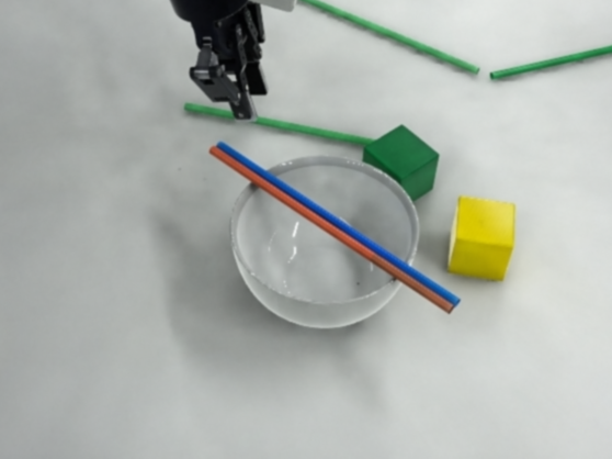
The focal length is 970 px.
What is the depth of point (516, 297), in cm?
83.9
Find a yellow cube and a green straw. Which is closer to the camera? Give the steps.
Yellow cube: at (484, 230), depth: about 82.1 cm
Green straw: at (313, 130), depth: about 94.9 cm
Compare the depths: 82.1 < 94.9
Answer: yellow cube
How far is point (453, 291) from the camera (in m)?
0.840
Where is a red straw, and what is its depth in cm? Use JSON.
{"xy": [293, 202], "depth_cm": 78.0}
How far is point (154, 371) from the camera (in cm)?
77.6
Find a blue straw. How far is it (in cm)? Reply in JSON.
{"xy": [228, 150], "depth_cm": 81.4}
